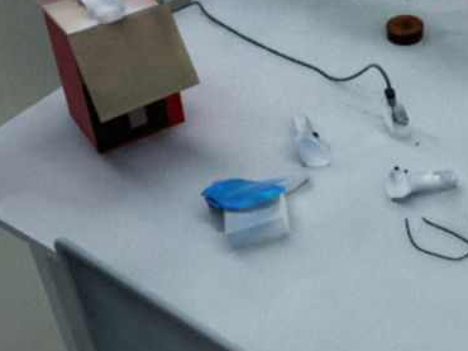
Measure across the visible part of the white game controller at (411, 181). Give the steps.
Actual size: about 12.7 cm
Edges: (385, 181), (457, 181)
Size in pixels = 457 - 385 = 72 px
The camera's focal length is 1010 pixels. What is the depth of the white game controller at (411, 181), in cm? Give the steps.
Distance = focal length * actual size / size in pixels = 1010 * 12.7 / 72 = 178.2 cm
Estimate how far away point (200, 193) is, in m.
1.822
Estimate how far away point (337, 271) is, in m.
1.654
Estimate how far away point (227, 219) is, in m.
1.692
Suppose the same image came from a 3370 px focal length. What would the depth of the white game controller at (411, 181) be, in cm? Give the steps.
Distance = focal length * actual size / size in pixels = 3370 * 12.7 / 72 = 594.4 cm
